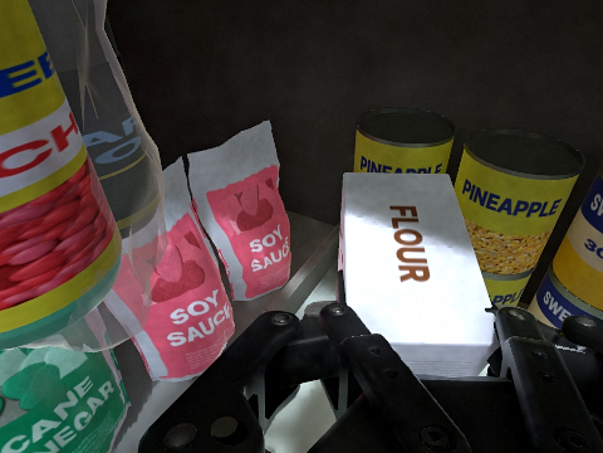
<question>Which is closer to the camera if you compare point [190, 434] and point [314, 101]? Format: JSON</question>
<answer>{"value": "point [190, 434]"}</answer>
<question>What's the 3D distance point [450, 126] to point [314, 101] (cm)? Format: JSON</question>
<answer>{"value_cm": 12.8}</answer>
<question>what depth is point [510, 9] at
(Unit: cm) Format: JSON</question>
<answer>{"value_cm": 22.4}</answer>
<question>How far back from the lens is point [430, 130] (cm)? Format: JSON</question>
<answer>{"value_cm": 25.1}</answer>
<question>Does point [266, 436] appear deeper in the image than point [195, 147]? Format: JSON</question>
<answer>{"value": false}</answer>
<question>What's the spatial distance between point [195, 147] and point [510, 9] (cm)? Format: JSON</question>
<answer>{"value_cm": 34.5}</answer>
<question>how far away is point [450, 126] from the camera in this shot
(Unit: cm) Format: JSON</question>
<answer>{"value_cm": 25.4}</answer>
